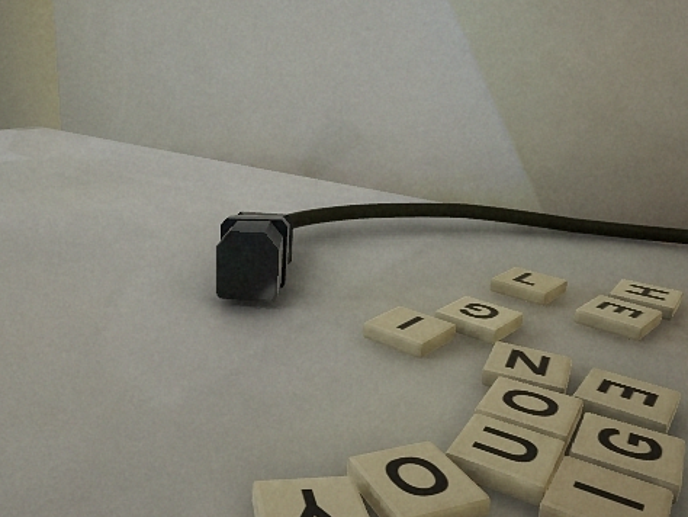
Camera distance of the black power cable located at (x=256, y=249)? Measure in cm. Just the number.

19.6

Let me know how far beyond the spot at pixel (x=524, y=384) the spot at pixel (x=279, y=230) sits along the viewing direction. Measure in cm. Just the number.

5.3

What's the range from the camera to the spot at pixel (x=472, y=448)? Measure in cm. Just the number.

13.5

